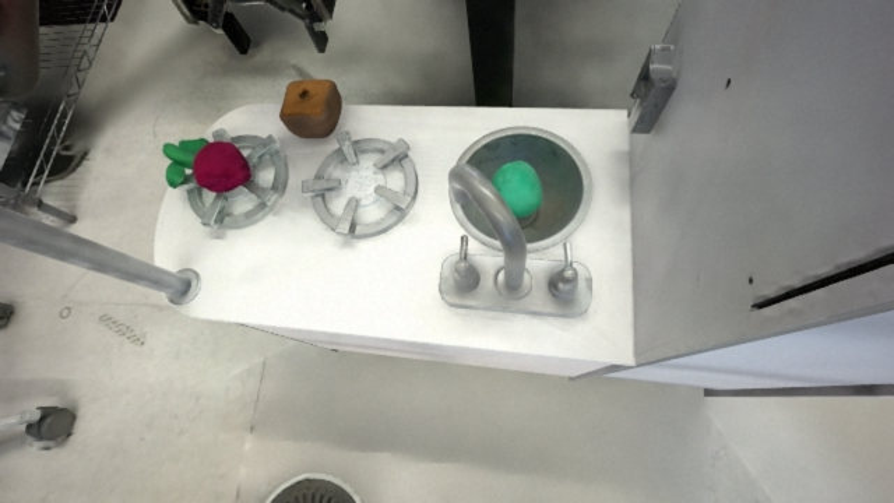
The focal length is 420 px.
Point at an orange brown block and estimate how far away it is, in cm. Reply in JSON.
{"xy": [305, 104], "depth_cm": 50.2}
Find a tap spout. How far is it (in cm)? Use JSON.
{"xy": [513, 238], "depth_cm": 31.5}
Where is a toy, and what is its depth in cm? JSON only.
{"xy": [220, 165], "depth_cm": 48.0}
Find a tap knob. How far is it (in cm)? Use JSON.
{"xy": [566, 284], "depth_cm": 39.3}
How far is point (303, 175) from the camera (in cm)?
53.3
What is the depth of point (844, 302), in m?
0.16
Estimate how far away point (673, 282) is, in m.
0.33
